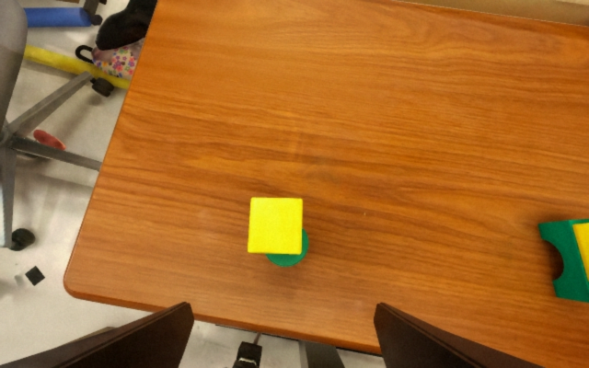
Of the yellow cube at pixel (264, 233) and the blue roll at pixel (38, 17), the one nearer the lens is the yellow cube.
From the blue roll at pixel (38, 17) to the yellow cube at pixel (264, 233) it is 1553mm.
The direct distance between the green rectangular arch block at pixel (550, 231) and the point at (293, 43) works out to 284mm.
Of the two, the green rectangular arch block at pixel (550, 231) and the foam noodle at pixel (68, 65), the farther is the foam noodle.
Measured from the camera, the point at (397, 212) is 243mm away.
